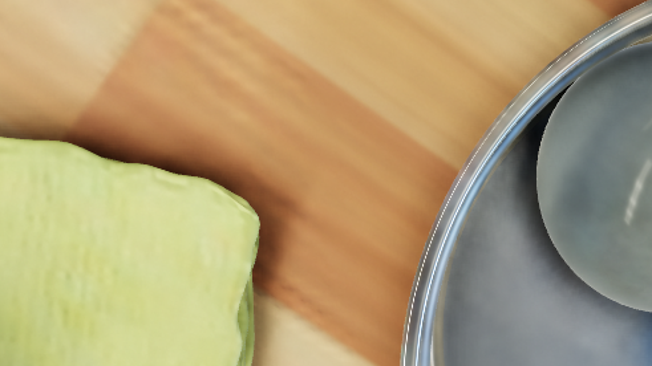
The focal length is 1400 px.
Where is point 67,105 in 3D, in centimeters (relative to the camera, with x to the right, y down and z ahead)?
(-3.4, -1.0, 18.9)

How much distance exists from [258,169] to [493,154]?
0.04 meters

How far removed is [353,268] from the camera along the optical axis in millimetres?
194

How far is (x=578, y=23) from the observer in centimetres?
19.3

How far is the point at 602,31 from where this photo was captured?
6.43 inches

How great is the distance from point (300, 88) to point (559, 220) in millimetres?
39

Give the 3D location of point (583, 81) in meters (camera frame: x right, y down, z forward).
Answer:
(0.034, -0.013, 0.183)

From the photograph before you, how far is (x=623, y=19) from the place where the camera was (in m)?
0.16

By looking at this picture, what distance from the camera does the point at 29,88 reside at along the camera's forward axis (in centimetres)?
18.9

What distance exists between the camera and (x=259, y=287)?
0.633 ft

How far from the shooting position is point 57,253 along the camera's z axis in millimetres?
182

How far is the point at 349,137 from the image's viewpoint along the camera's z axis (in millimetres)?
192

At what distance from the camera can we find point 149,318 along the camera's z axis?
0.602ft

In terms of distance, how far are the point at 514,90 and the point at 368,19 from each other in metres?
0.02

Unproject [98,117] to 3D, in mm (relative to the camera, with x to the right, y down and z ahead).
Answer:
(-30, -9, 190)
